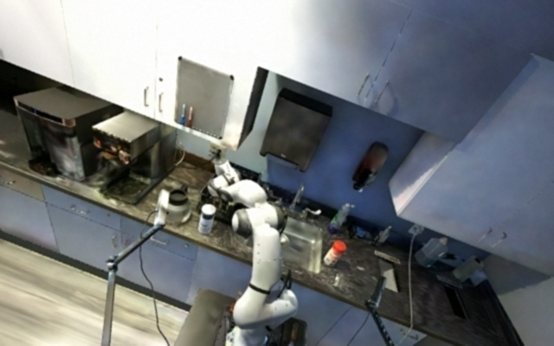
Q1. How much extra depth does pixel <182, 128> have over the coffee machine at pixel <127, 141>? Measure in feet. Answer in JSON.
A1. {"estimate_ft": 0.6}

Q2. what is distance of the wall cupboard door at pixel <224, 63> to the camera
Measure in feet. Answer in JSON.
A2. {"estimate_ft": 3.8}

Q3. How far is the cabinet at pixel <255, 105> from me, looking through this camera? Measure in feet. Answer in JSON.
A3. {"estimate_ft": 4.8}

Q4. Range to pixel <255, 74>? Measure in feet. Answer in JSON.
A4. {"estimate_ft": 3.8}

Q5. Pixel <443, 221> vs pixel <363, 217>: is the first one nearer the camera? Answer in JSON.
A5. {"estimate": true}

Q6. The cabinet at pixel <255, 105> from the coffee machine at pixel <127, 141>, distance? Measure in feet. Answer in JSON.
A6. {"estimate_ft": 2.3}

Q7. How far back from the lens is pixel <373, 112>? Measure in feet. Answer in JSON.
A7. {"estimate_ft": 4.8}

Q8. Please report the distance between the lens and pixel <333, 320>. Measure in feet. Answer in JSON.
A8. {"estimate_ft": 5.1}

